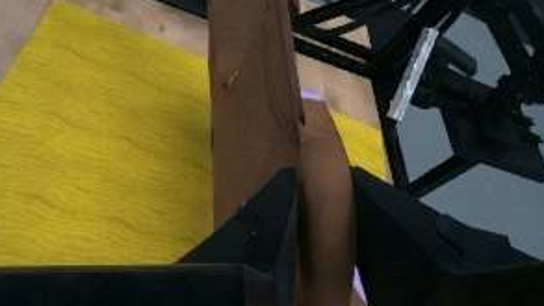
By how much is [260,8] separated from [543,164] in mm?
1023

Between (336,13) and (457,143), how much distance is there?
1.329ft

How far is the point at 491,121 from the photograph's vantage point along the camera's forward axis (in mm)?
930

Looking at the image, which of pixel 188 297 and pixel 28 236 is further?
pixel 28 236

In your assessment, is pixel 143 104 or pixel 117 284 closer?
pixel 117 284

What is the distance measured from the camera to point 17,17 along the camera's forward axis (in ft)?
1.733

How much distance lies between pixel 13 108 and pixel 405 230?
0.384m

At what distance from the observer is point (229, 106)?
0.220m

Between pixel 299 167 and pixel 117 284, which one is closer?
pixel 117 284

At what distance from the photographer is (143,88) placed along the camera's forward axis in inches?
17.06

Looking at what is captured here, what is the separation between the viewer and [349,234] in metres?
0.089

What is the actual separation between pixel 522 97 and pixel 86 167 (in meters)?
0.850

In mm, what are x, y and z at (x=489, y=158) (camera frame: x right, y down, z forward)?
(472, 11, 902)

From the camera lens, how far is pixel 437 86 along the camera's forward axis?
2.995 feet

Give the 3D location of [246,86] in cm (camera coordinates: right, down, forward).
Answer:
(-1.2, -3.2, 19.9)

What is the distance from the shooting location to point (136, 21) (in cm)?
61.9

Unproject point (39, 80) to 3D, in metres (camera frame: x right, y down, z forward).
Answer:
(-0.215, -0.067, 0.383)

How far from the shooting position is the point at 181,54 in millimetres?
482

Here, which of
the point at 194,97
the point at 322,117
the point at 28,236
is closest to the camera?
the point at 28,236

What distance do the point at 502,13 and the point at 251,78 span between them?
3.185 feet

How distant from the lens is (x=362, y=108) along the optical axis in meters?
0.770

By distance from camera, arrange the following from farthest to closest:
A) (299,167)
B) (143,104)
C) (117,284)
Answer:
(143,104)
(299,167)
(117,284)

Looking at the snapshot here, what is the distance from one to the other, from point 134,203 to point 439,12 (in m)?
0.589
